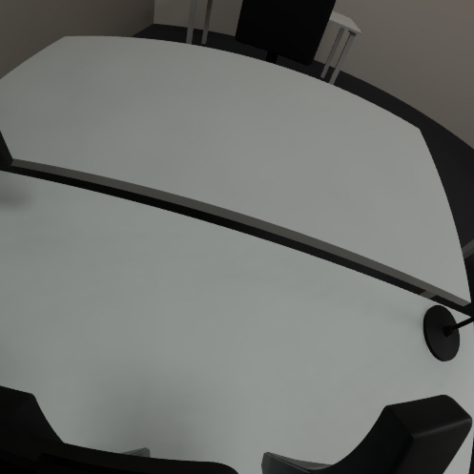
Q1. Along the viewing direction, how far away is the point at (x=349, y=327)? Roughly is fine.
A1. roughly 0.41 meters

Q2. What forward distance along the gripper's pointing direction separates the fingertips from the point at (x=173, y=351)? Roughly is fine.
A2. roughly 0.22 meters

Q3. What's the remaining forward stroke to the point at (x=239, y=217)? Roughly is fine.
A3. roughly 0.38 meters

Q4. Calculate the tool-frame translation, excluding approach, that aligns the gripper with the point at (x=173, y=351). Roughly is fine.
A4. left 0.05 meters, then down 0.05 meters

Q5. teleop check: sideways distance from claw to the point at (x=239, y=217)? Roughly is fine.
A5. right 0.05 meters

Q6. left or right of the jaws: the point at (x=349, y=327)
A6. right

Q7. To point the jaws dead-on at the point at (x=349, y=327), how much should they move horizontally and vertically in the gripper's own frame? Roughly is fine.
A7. right 0.21 meters, then down 0.05 meters

